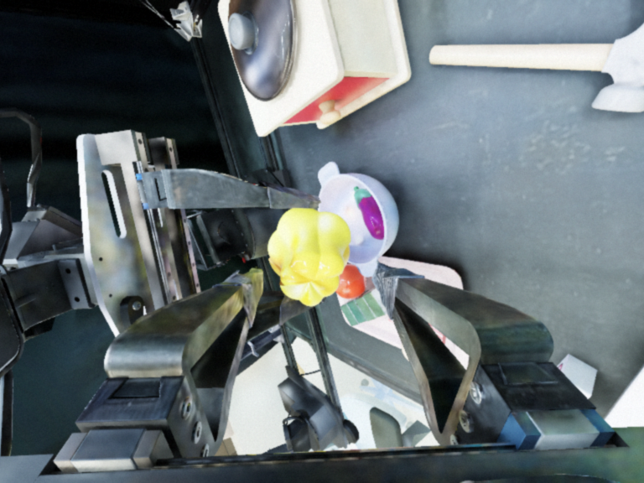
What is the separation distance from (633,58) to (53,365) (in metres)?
0.80

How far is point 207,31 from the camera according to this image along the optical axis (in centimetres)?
54.5

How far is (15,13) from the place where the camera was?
41.2 centimetres

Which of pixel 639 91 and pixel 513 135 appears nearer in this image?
pixel 639 91

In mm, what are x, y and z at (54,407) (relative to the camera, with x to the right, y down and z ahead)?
(-467, 288, 458)

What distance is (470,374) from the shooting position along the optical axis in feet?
0.24

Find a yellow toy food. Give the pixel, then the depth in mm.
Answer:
(319, 291), 139 mm

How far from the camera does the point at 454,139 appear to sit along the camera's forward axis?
275 mm

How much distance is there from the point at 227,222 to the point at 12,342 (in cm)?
38.9

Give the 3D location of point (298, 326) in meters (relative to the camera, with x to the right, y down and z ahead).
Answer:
(-0.065, 0.220, 0.694)

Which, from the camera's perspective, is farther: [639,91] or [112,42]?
[112,42]

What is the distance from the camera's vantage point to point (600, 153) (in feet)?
0.67

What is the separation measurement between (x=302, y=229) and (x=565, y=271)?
24.9 cm

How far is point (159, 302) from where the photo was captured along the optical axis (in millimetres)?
158

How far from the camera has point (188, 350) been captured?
71 mm

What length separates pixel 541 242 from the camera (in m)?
0.25

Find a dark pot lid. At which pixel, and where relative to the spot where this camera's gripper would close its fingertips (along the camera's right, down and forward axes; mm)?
(267, 66), offset (-49, -181, 105)

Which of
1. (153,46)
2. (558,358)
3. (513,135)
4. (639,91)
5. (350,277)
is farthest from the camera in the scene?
(153,46)

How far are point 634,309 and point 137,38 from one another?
807mm
